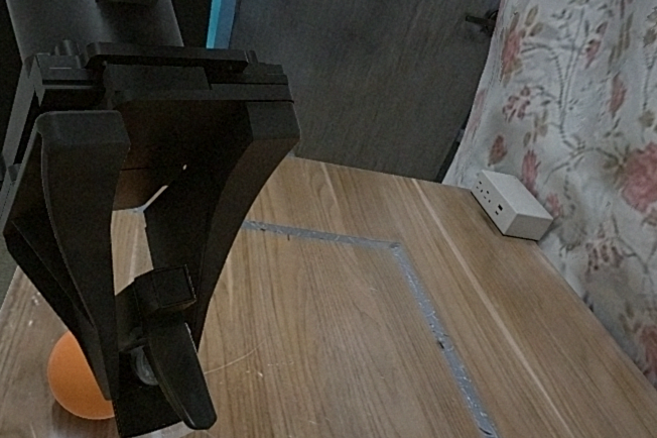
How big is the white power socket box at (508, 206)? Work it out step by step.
Physical size ≈ 15.0 cm
Opposite edges: (479, 173), (538, 239)
Size in pixels = √((538 − 479)² + (239 − 173)²) = 89 px
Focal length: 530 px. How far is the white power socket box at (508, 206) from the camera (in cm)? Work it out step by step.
Distance from the camera = focal length × physical size ÷ size in pixels = 530 × 15.0 ÷ 89 = 89.3 cm
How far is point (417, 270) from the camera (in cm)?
69.7
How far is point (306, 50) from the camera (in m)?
1.935
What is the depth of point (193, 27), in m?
1.786
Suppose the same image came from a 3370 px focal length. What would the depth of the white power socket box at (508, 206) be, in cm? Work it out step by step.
Distance from the camera = focal length × physical size ÷ size in pixels = 3370 × 15.0 ÷ 89 = 568.0 cm
